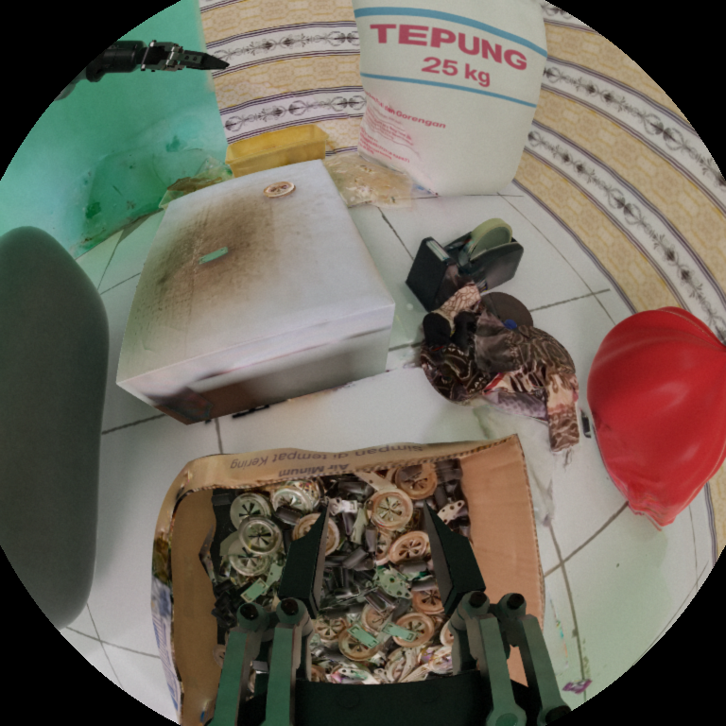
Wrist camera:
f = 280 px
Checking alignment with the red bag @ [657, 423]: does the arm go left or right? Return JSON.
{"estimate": "right"}
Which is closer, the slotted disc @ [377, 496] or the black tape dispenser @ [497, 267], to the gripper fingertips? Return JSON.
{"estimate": "slotted disc"}
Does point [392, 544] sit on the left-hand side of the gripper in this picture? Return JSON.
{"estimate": false}
